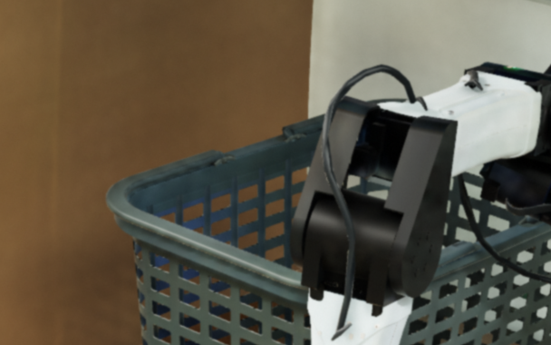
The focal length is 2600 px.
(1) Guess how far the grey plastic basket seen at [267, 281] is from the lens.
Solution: ~2.09 metres.
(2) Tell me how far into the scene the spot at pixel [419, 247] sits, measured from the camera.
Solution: ~1.81 metres.
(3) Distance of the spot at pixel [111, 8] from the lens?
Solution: ~2.45 metres.
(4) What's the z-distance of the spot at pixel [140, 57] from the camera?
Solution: ~2.51 metres.
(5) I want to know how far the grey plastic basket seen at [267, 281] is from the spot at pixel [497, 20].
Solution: ~0.60 metres.
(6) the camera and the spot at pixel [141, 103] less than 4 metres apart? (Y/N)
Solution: Y.
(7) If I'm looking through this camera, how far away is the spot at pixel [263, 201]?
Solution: ~2.38 metres.
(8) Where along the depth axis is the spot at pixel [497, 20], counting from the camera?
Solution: ~2.59 metres.
